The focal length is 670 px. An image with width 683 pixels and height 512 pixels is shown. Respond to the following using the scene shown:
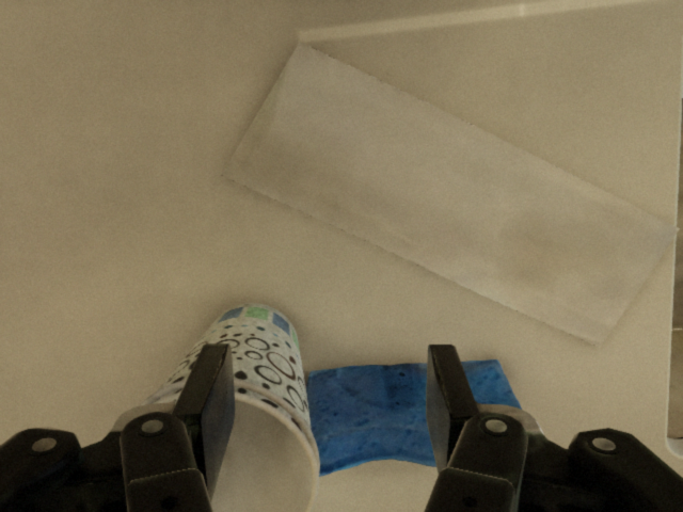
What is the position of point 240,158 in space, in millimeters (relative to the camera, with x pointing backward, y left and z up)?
(-360, 54, 52)

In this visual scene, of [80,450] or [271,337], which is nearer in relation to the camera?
[80,450]

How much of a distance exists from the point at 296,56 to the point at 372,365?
0.184m

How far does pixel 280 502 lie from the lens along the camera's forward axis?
31.8 centimetres

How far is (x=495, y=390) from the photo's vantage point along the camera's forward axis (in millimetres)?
370

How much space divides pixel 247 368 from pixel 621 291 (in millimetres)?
221

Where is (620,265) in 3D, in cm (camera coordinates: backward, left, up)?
(-37.9, -15.7, -0.5)

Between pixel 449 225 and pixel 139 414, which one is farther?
pixel 449 225

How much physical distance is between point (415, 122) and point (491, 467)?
0.855ft

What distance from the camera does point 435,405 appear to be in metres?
0.152

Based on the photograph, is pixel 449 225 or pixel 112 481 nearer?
pixel 112 481

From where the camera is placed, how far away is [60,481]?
0.117m

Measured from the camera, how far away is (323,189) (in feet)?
1.201

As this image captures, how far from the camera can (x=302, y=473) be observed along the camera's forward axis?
0.315 meters

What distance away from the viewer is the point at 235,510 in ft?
1.066

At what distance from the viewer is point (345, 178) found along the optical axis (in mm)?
364
